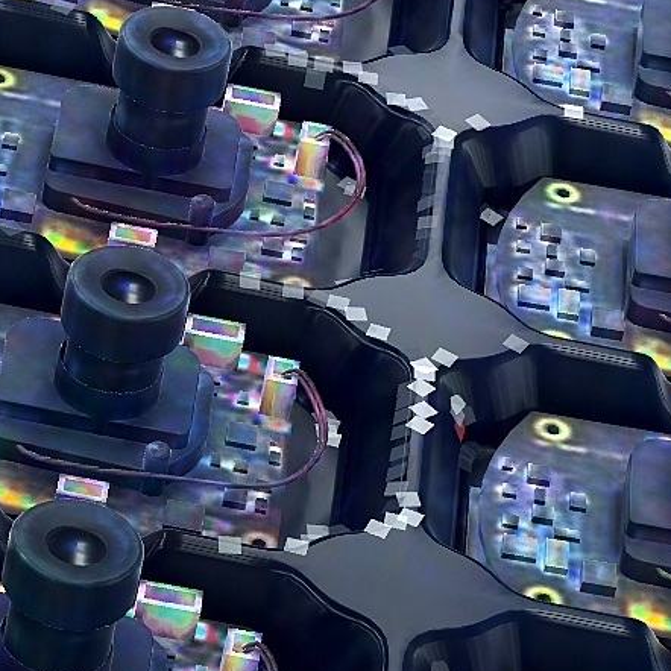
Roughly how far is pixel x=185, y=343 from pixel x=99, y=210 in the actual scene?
2.7 cm

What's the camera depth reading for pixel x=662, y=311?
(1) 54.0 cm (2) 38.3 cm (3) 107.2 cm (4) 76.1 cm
(1) 54.0 cm

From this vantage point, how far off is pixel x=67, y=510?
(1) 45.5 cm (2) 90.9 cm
(1) 45.5 cm

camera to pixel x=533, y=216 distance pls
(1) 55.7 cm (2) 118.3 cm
(1) 55.7 cm

